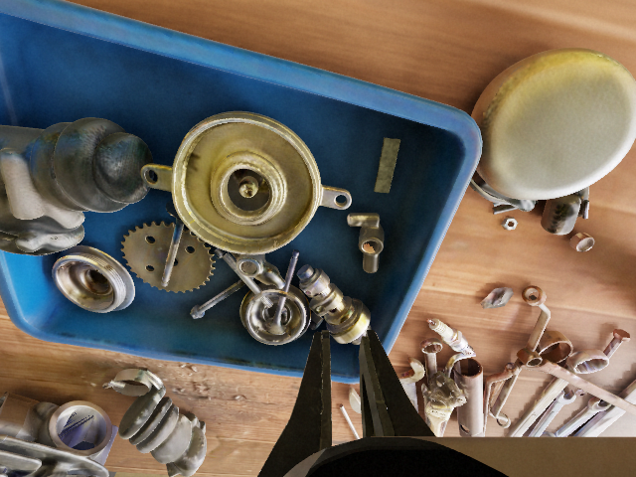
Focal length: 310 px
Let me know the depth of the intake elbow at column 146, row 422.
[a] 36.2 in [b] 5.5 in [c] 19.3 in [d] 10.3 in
d
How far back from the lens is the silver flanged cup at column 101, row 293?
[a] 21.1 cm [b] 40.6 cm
a
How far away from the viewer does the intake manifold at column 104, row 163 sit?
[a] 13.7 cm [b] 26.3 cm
a
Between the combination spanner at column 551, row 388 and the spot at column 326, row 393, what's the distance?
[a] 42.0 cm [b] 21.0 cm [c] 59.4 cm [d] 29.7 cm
d
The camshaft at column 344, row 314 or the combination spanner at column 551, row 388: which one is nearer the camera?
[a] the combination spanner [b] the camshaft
b
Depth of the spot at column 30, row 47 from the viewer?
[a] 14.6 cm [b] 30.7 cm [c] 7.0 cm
a
